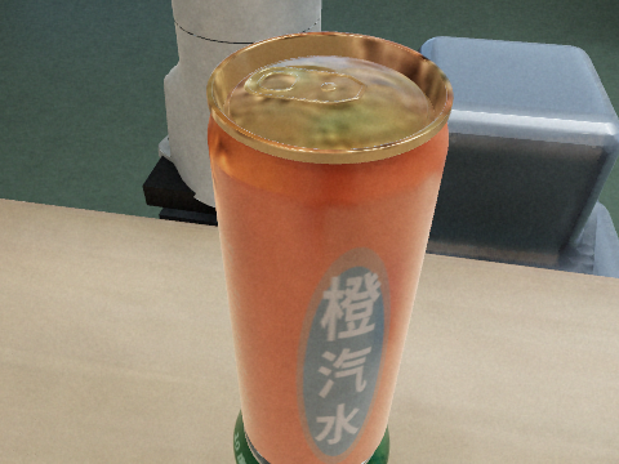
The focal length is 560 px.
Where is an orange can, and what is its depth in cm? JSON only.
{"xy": [323, 142], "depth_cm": 11.4}
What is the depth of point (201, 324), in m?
0.401
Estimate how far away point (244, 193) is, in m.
0.119
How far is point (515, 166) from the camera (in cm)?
57.7
